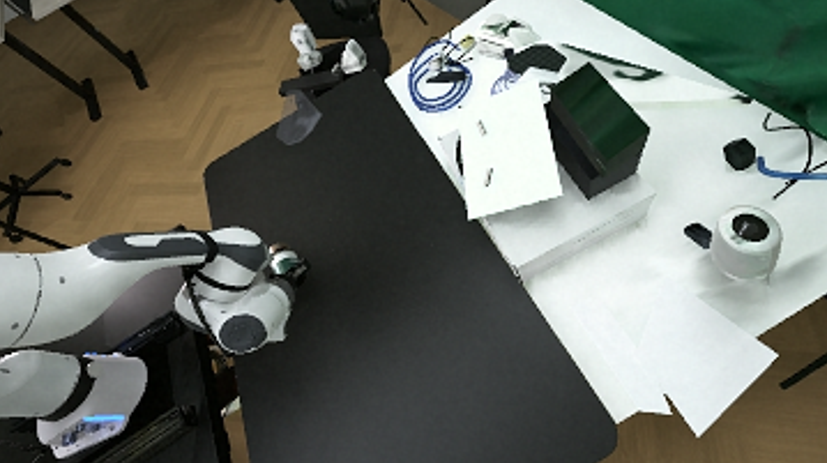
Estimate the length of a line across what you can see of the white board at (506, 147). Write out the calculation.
Real size ≈ 20.5 cm
Edge pixels: (463, 157), (550, 139)
Apparent size = √((550 - 463)² + (157 - 139)²) = 89 px
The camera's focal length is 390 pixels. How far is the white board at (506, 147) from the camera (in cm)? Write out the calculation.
Depth = focal length × real size / apparent size = 390 × 20.5 / 89 = 89.8 cm
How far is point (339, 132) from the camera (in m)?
1.276
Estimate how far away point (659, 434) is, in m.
1.291
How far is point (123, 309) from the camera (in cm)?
108.2
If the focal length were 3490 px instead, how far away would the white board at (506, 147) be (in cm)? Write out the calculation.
Depth = focal length × real size / apparent size = 3490 × 20.5 / 89 = 803.9 cm
